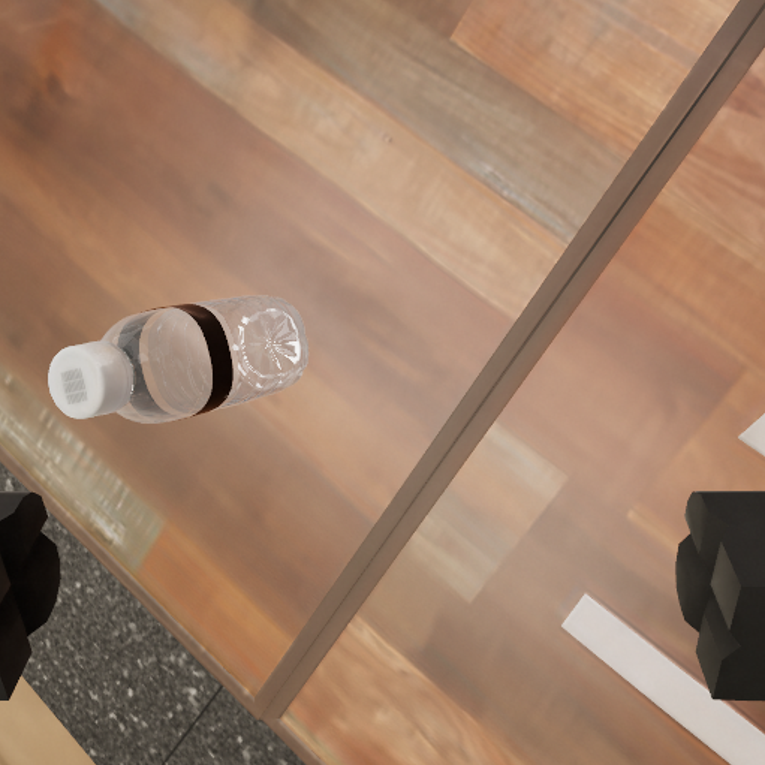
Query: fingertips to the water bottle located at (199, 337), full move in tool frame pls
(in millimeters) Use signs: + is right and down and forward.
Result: (-101, 134, 275)
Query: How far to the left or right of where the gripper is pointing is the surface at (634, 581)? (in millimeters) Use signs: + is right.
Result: 118
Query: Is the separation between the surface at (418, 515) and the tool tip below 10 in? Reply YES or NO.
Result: NO
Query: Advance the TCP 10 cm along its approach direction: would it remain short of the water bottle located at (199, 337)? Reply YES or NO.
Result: YES
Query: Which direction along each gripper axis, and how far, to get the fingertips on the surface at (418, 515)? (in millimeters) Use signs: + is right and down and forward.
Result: (5, 261, 290)
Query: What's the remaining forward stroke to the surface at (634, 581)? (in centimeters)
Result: 23.9
